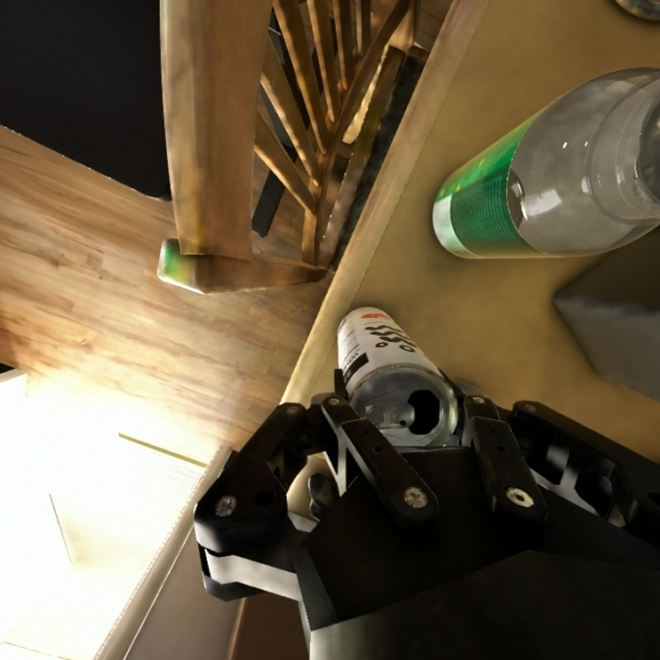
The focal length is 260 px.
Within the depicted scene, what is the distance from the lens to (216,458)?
112.0 centimetres

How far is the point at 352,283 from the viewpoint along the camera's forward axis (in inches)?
10.11

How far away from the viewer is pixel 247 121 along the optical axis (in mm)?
174

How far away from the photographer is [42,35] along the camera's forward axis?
201 millimetres

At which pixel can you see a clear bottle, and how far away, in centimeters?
(576, 204), 11.7 centimeters

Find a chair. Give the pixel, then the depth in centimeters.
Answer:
(207, 145), 14.3 centimeters

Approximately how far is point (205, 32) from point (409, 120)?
164 millimetres

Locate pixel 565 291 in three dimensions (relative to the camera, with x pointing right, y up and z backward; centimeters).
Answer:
(22.0, 3.6, -24.8)

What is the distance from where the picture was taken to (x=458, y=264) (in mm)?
252

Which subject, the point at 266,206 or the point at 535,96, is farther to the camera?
the point at 266,206

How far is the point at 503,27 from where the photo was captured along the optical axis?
20.7cm

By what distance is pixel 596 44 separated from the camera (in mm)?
210

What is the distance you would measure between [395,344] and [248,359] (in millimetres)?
1040

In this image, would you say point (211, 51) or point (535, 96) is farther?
point (535, 96)

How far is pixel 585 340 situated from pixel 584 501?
0.783ft

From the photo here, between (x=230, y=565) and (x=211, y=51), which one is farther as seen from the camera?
(x=211, y=51)

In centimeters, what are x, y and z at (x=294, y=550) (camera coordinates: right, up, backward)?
(-0.9, -5.5, -6.5)

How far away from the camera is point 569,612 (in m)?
0.030
